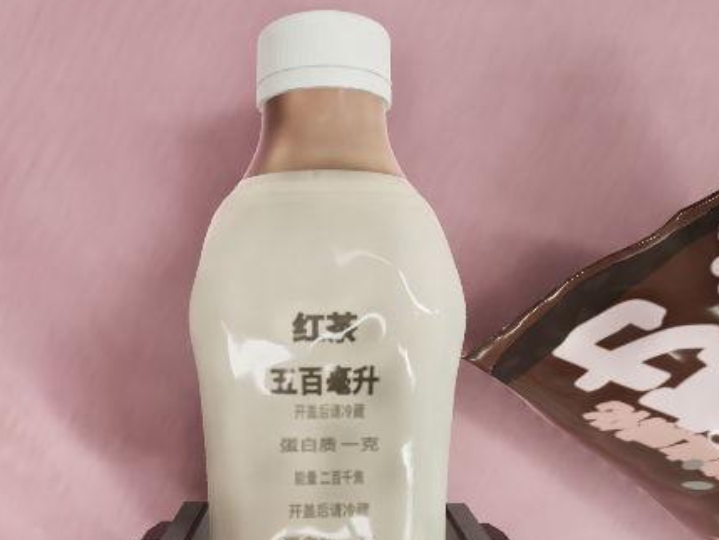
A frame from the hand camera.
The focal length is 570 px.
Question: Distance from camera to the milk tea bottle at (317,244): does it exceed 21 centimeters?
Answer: No

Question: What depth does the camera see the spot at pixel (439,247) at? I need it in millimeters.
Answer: The spot at pixel (439,247) appears at a camera distance of 117 millimeters.

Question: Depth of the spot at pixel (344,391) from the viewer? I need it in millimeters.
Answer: The spot at pixel (344,391) lies at roughly 107 millimeters from the camera.

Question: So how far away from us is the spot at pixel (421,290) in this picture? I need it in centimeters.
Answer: In this image, the depth of the spot at pixel (421,290) is roughly 10.9 centimeters.

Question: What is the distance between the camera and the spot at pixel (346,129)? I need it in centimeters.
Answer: Relative to the camera, the spot at pixel (346,129) sits at a depth of 12.2 centimeters.

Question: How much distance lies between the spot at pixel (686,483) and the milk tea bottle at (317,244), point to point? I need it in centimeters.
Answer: As the crow flies, the spot at pixel (686,483) to the milk tea bottle at (317,244) is 11.4 centimeters.

